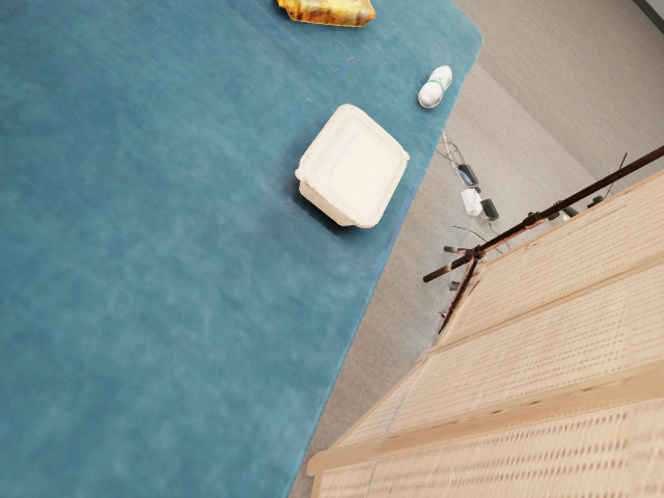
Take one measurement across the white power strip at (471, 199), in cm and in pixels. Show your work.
Actual size ~ 11.7 cm
Opposite edges: (468, 189), (477, 215)
Apparent size = sqrt((477 - 468)**2 + (215 - 189)**2) = 28 px
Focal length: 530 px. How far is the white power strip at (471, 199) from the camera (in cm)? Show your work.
Depth = focal length * actual size / apparent size = 530 * 11.7 / 28 = 221.5 cm
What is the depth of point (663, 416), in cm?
65.8
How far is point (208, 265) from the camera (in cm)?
57.7
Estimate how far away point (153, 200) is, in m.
0.573
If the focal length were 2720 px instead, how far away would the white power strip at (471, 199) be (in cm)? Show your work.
Depth = focal length * actual size / apparent size = 2720 * 11.7 / 28 = 1136.6 cm
